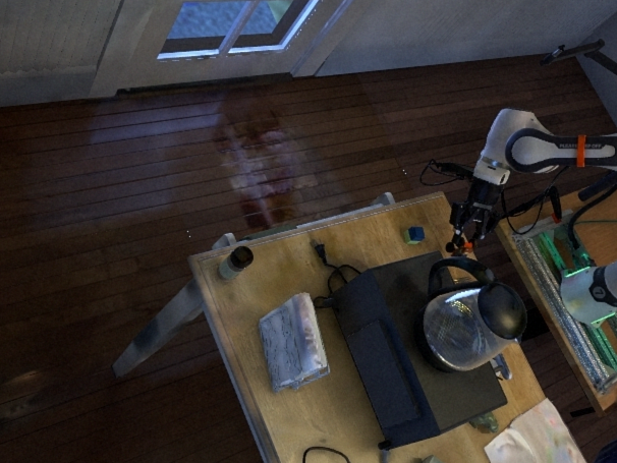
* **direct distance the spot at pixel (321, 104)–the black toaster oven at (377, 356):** 6.2 ft
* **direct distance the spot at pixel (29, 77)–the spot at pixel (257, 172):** 3.0 ft
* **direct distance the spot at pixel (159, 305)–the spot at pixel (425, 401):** 4.1 ft
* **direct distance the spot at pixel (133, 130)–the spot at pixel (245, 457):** 4.2 ft
